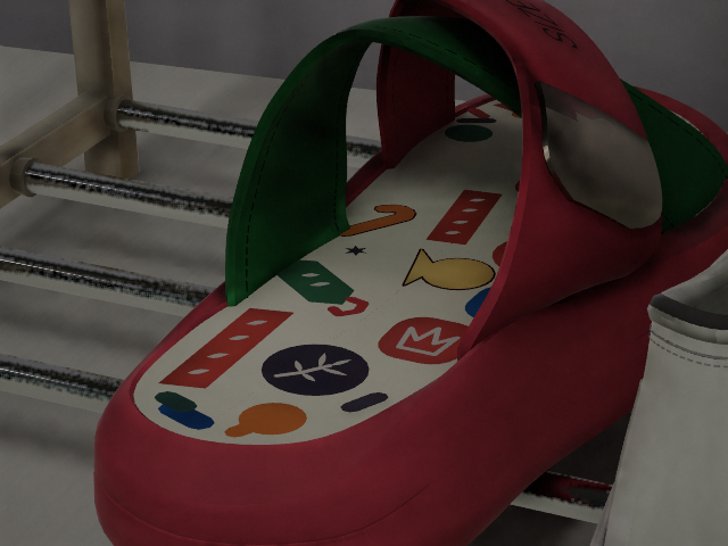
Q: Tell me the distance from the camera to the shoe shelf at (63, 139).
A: 77.7 centimetres, roughly.
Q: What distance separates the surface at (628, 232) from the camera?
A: I'd estimate 57.4 centimetres.
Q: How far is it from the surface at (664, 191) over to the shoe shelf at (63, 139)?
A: Roughly 24.3 centimetres in a straight line.
